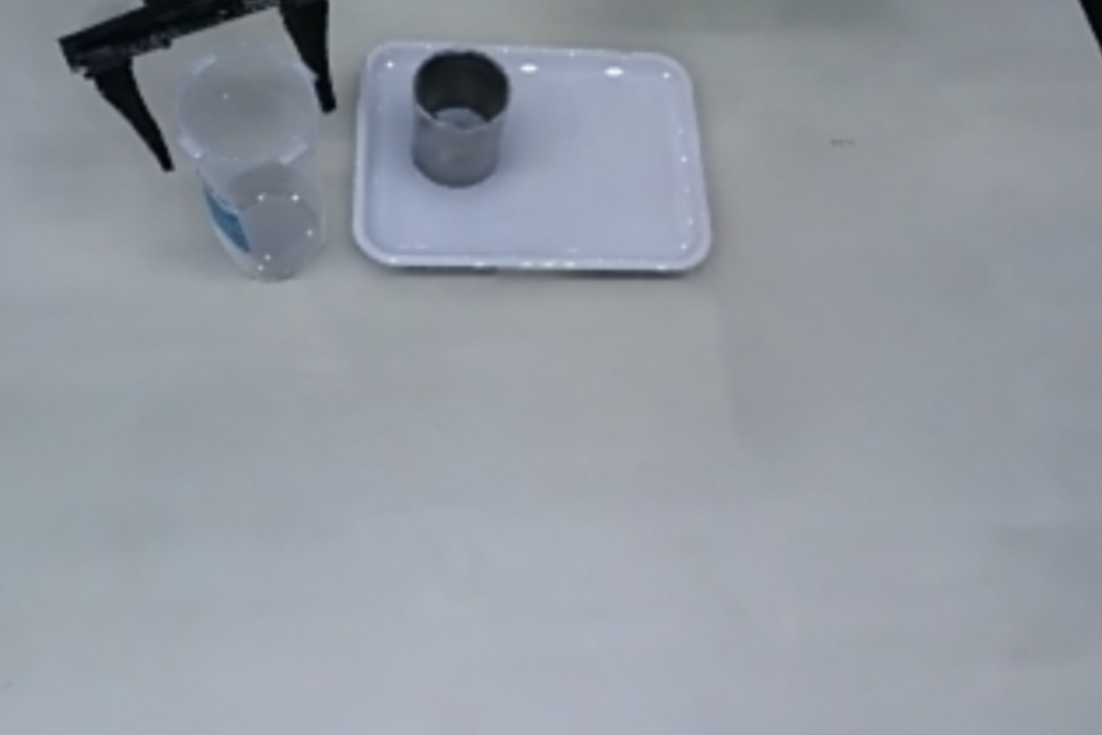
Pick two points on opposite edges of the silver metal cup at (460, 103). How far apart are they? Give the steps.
Actual size ≈ 10.1 cm
Edges: (454, 188), (464, 49)
Size in the image = √((464 - 454)² + (188 - 49)²) = 139 px
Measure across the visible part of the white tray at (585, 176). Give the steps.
Actual size ≈ 26.2 cm
Edges: (357, 155), (703, 155)
Size in the image = 703 - 357 = 346 px
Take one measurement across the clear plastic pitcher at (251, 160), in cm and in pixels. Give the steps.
Actual size ≈ 7.0 cm
Edges: (196, 164), (317, 157)
Size in the image = √((317 - 196)² + (164 - 157)²) = 121 px
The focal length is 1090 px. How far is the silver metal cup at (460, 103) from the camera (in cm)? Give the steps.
Distance = focal length × actual size / size in the image = 1090 × 10.1 / 139 = 79.2 cm
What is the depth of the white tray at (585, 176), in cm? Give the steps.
Distance = focal length × actual size / size in the image = 1090 × 26.2 / 346 = 82.5 cm
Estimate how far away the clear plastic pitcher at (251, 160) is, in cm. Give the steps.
Distance = focal length × actual size / size in the image = 1090 × 7.0 / 121 = 63.1 cm
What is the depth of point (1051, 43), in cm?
95.9
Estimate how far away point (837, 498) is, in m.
0.735
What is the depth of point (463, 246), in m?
0.788
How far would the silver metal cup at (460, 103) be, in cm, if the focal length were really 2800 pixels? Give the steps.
Distance = focal length × actual size / size in the image = 2800 × 10.1 / 139 = 203.5 cm
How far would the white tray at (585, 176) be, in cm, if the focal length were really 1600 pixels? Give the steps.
Distance = focal length × actual size / size in the image = 1600 × 26.2 / 346 = 121.2 cm
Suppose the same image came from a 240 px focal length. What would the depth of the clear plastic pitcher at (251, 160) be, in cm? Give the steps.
Distance = focal length × actual size / size in the image = 240 × 7.0 / 121 = 13.9 cm
